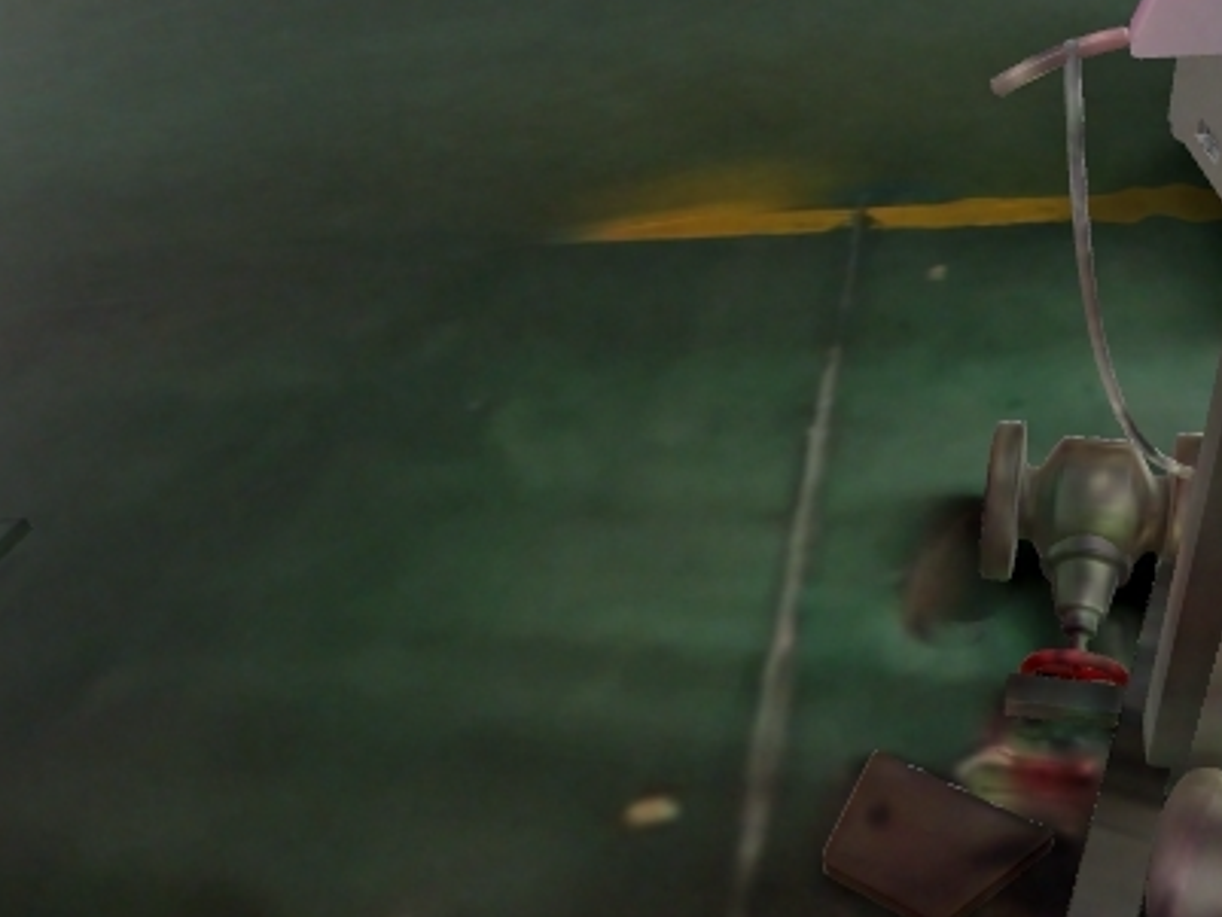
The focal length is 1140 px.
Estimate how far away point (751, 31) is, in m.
2.15
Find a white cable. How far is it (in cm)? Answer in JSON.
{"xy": [1095, 327], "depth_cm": 66.0}
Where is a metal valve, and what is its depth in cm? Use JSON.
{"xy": [1052, 501], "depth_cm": 105.3}
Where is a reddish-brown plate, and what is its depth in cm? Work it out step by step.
Location: (952, 860)
Edge pixels: (844, 807), (1001, 886)
Size in the image = √((1001 - 844)² + (886 - 807)²) = 176 px
Physical size ≈ 14.3 cm
Distance = focal length × physical size / size in the image = 1140 × 14.3 / 176 = 92.6 cm
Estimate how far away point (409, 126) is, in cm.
214.0
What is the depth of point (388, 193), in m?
1.97
